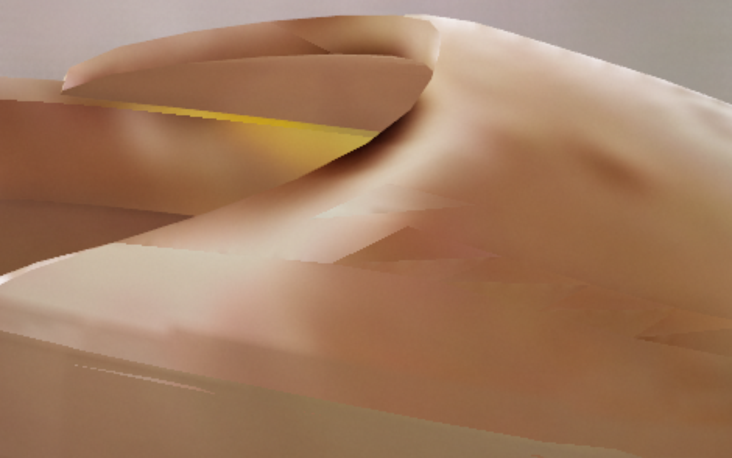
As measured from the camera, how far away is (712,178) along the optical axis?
1.819 feet

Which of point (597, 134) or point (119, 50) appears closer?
point (597, 134)

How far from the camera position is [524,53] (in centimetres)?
57.1

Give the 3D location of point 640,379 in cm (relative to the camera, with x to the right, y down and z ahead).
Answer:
(4.7, 2.6, 53.2)

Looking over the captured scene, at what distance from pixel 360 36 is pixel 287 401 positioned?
8.1 centimetres

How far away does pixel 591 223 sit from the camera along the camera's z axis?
539 mm

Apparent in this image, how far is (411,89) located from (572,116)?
58 mm

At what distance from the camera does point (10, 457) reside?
562 millimetres

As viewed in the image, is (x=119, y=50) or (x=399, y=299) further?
(x=119, y=50)

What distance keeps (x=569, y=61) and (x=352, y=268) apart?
69 millimetres

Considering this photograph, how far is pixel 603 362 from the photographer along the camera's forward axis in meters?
0.532

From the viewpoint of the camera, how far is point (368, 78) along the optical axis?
604mm

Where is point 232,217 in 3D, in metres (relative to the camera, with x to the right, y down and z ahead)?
(-0.023, -0.002, 0.538)

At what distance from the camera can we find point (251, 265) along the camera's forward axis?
53.6 cm

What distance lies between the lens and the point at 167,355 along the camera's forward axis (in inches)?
21.39

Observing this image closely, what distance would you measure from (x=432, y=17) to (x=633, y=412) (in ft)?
0.303

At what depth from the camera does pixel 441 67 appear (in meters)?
0.555

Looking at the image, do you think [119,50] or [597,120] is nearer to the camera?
[597,120]

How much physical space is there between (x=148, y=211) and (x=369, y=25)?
0.213 ft

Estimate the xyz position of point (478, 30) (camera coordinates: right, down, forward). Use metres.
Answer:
(0.021, -0.037, 0.576)

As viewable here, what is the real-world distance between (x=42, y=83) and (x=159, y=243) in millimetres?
86
